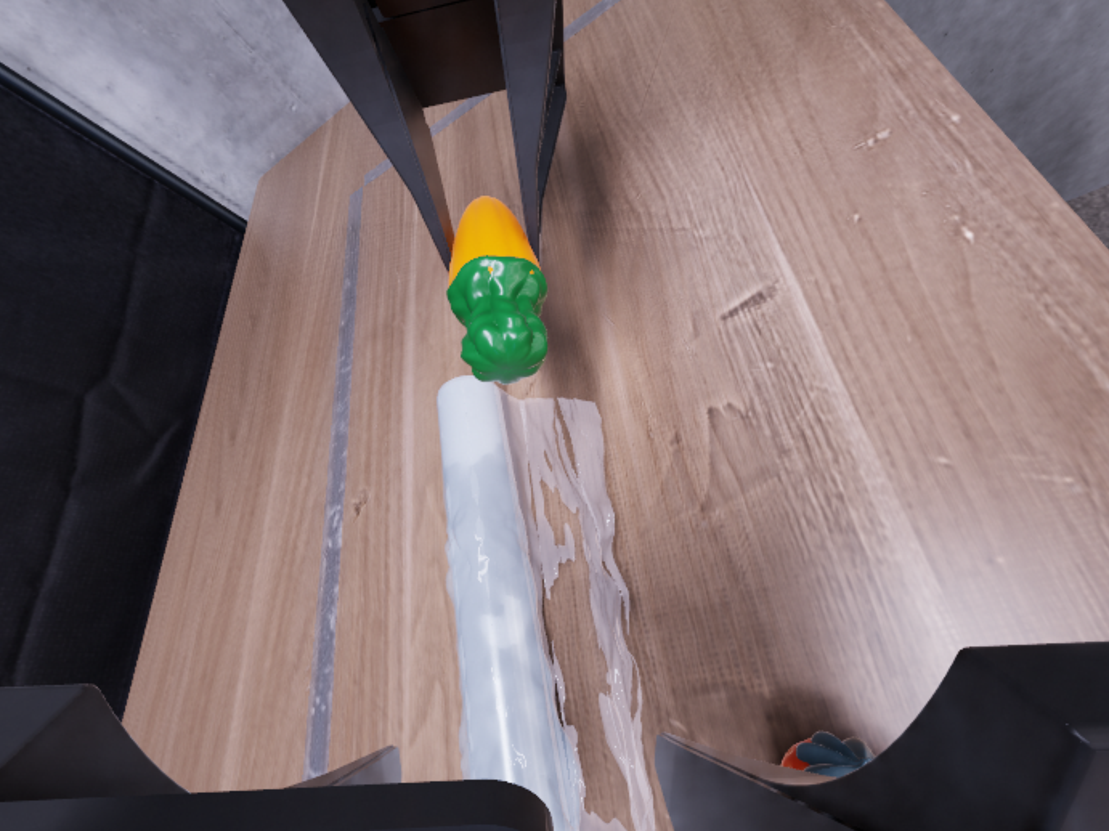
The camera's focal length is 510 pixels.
Need depth of the orange toy carrot from the camera.
1) 190 millimetres 2) 399 millimetres
Answer: 1)
The orange toy carrot: how wide?
1) 19 millimetres 2) 40 millimetres
Answer: 2)
